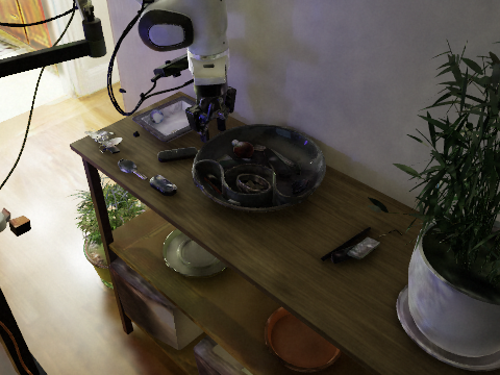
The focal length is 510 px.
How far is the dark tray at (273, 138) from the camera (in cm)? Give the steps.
Physical size: about 27.6 cm
Opposite edges: (192, 168), (325, 168)
Size in pixels = 325 - 192 = 133 px
Distance = focal length * physical size / size in pixels = 510 * 27.6 / 133 = 105.8 cm
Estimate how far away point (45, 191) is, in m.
2.311
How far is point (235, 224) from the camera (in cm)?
100.1
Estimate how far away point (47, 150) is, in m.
2.561
